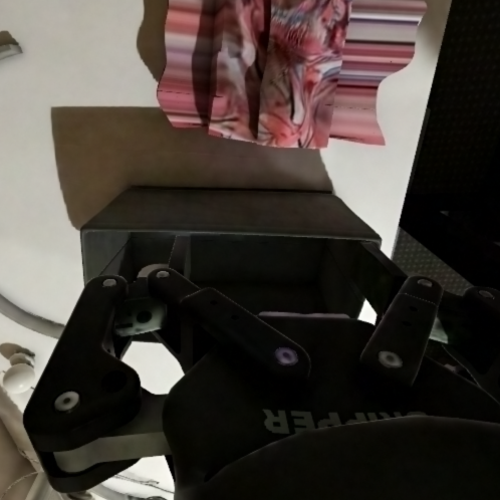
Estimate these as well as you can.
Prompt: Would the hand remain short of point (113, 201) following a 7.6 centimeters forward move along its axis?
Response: Yep.

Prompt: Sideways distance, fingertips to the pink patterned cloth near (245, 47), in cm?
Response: 0.7 left

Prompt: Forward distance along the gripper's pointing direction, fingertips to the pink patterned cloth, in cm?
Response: 12.6

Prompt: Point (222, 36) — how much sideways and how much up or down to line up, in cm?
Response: 2.5 left and 11.8 up

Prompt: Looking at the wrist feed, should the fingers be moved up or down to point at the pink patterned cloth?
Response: up

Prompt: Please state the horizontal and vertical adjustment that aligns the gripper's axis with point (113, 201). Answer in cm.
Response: 14.9 left and 3.0 down

